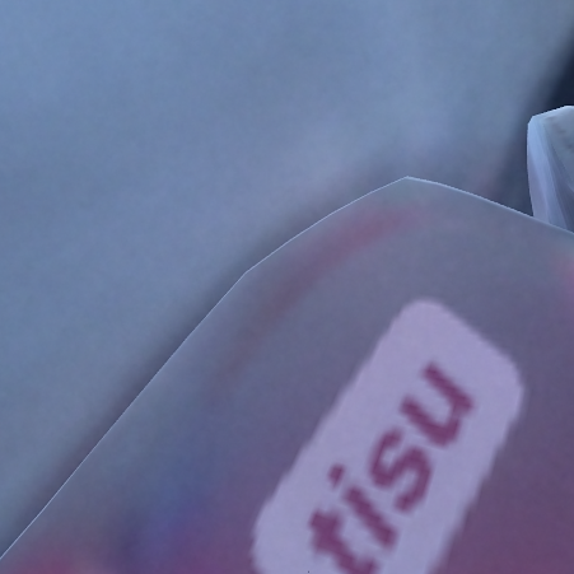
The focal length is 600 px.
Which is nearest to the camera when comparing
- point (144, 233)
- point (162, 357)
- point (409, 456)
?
point (409, 456)

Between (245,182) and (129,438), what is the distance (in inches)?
2.78

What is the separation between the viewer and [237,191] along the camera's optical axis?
15.7 cm

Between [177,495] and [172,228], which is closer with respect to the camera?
[177,495]

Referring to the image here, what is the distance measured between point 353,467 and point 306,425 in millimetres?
12

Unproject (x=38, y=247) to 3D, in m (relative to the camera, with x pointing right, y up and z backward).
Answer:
(-0.052, 0.008, -0.127)

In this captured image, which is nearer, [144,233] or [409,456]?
[409,456]

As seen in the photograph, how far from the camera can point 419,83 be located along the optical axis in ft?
0.616

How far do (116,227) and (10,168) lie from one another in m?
0.027

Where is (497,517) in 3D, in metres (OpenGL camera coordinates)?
(0.032, -0.035, -0.092)

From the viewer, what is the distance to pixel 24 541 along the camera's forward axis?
119 millimetres

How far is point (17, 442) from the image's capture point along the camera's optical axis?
145 millimetres

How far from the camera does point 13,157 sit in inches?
4.57

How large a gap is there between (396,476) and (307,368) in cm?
2.8

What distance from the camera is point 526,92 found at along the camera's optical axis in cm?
23.5

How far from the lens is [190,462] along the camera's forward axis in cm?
11.3

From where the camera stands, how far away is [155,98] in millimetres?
130

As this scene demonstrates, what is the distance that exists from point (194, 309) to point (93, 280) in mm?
32

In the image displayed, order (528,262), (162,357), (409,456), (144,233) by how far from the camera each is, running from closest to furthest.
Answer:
1. (409,456)
2. (528,262)
3. (144,233)
4. (162,357)

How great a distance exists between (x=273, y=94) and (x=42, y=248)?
2.63 inches

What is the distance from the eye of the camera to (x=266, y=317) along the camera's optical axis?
0.129 metres

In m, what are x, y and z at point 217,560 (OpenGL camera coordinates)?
(-0.011, -0.044, -0.099)

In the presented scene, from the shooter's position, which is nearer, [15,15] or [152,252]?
[15,15]
